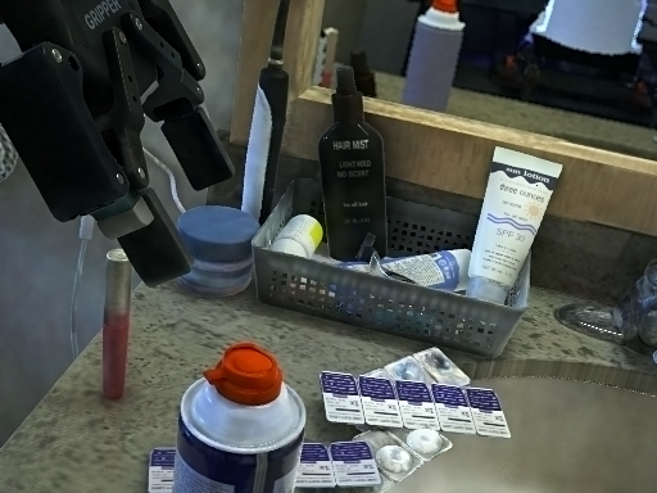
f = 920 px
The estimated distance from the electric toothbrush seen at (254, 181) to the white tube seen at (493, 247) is 22 centimetres.
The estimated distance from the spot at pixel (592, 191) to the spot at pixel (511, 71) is 13 centimetres.
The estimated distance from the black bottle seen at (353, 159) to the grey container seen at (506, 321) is 20 centimetres.
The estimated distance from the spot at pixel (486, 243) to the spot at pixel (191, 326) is 26 centimetres.
